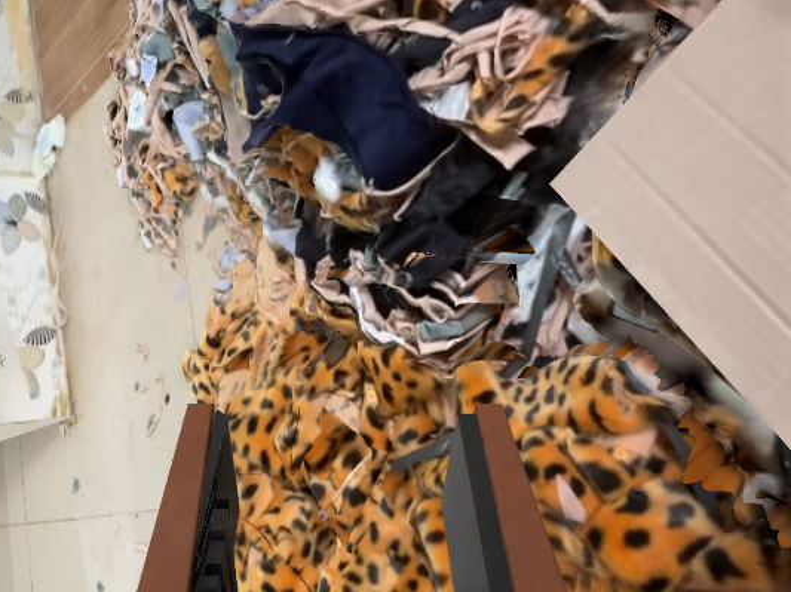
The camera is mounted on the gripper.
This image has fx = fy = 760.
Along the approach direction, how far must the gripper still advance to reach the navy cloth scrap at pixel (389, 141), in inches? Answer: 14.3 inches
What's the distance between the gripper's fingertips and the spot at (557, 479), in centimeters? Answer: 33.1 centimeters
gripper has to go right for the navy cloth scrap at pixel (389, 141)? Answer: yes
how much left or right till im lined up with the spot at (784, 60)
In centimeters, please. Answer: 21.6 centimeters right
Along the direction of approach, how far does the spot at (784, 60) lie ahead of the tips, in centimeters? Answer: 26.2 centimeters
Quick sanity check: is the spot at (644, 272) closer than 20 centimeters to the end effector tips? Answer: no
